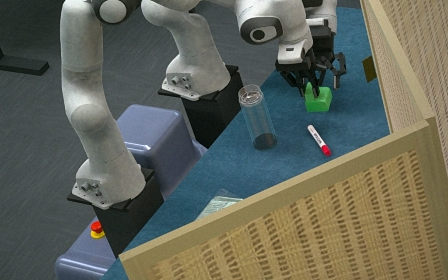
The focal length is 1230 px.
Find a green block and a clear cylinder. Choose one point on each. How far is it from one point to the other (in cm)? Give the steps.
Green block: pixel (326, 95), depth ≈ 339.9 cm
Clear cylinder: pixel (261, 115), depth ≈ 341.0 cm
Offset across the image ≈ 18.8 cm
Depth offset = 341.0 - 339.9 = 1.1 cm
Straight-line distance = √(offset across the image² + depth offset²) = √(18.8² + 1.1²) = 18.8 cm
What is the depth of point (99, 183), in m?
3.434
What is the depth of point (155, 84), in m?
5.254
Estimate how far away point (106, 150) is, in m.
3.368
